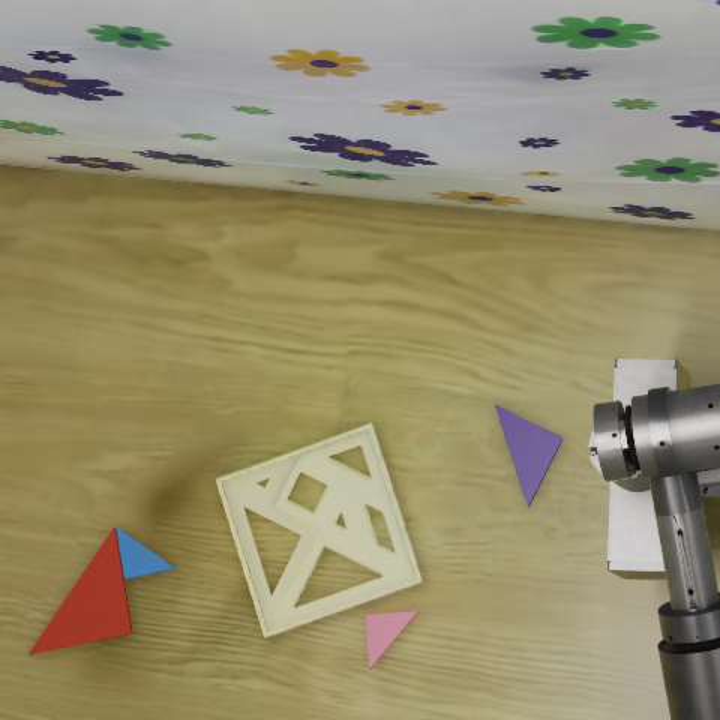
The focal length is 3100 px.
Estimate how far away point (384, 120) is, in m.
2.01
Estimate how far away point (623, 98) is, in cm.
193.4
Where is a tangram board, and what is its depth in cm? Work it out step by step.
Pixel: (284, 615)
Opposite edges: (292, 451), (345, 610)
Apparent size = sqrt((345 - 292)^2 + (610 - 451)^2) = 168 px
True size ≈ 12.9 cm
Distance = focal length * true size / apparent size = 3100 * 12.9 / 168 = 238.0 cm
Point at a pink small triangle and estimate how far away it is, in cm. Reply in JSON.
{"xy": [384, 638], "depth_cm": 233.9}
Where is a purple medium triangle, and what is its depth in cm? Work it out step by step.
Pixel: (534, 441)
Opposite edges: (511, 456), (562, 439)
Apparent size = sqrt((562 - 511)^2 + (456 - 439)^2) = 54 px
True size ≈ 4.0 cm
Distance = focal length * true size / apparent size = 3100 * 4.0 / 54 = 229.6 cm
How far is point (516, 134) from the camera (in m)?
2.03
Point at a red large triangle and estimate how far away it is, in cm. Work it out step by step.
Pixel: (105, 614)
Opposite edges: (72, 591), (131, 631)
Apparent size = sqrt((131 - 72)^2 + (631 - 591)^2) = 71 px
True size ≈ 5.7 cm
Distance = focal length * true size / apparent size = 3100 * 5.7 / 71 = 248.9 cm
